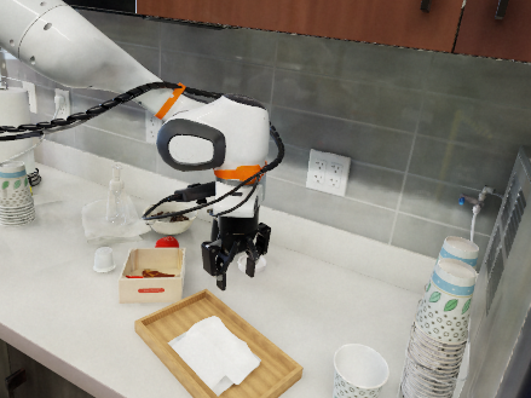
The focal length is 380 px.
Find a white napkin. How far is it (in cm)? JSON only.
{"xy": [230, 361], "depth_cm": 70.4}
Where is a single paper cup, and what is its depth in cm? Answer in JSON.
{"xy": [351, 388], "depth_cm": 58.5}
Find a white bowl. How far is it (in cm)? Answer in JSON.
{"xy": [182, 228], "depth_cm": 113.7}
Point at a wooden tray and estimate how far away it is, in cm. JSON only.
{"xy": [278, 386], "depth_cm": 66.2}
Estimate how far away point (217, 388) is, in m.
0.655
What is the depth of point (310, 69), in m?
1.008
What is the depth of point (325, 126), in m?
1.027
